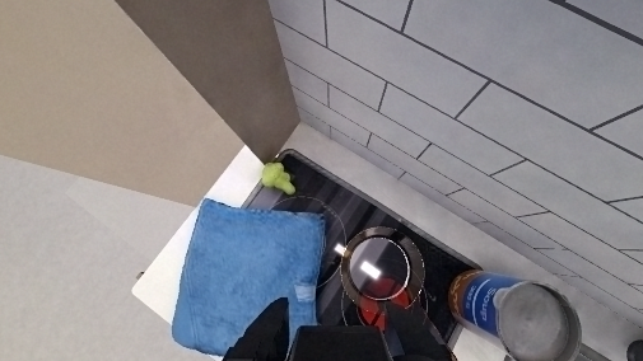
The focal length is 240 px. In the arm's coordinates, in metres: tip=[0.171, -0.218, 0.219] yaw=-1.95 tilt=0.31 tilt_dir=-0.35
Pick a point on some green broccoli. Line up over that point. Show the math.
Green broccoli: pixel (276, 173)
Where the gripper would land: (336, 282)
Error right in the image ~ -0.067 m
Error up in the image ~ 0.120 m
Image right, in the arm's axes = (cos(yaw), sin(yaw)) = (cos(-1.95), sin(-1.95)) = (-0.370, -0.929)
Image up, in the arm's axes = (-sin(yaw), cos(yaw)) = (0.929, -0.370)
Move = error right * image right + error up * image up = -0.067 * (-0.370, -0.929) + 0.120 * (0.929, -0.370) = (0.136, 0.018) m
Goal = tip + move = (0.171, -0.218) + (0.136, 0.018) = (0.307, -0.200) m
Distance to move = sqrt(0.136**2 + 0.018**2) = 0.137 m
Already lined up (within 0.02 m)? 0.137 >= 0.02, so no
